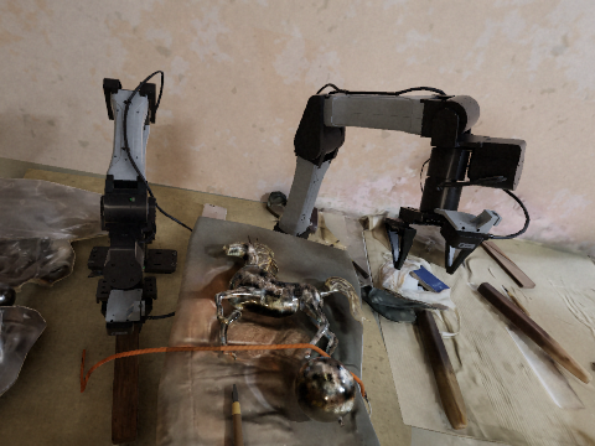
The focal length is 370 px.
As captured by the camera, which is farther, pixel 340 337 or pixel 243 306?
pixel 340 337

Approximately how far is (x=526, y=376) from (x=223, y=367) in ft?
2.604

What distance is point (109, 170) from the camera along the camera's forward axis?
595mm

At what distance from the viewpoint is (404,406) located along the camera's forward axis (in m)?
0.775

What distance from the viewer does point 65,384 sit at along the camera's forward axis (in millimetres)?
630

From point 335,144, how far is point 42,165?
0.926 meters

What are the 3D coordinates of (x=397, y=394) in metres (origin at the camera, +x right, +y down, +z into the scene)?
(0.203, 0.354, 0.793)

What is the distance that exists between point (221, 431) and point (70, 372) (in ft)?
1.356

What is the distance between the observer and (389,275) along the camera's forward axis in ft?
3.409

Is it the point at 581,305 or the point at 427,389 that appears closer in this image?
the point at 427,389

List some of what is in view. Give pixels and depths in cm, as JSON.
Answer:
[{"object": "long wooden bar", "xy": [441, 361], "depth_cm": 85.4}, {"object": "reddish-brown wooden block", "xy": [130, 384], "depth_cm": 60.9}, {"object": "translucent plastic sheet", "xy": [41, 211], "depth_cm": 87.0}]

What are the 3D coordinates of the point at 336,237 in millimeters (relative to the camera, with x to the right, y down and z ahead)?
(117, 44, 1174)

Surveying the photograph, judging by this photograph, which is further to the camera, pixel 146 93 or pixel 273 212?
pixel 273 212

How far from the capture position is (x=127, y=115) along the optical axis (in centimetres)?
63.7

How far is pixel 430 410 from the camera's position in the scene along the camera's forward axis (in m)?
0.785

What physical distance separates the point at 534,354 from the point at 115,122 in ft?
3.586

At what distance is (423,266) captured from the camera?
1.121 m

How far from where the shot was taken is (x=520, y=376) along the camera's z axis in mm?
918
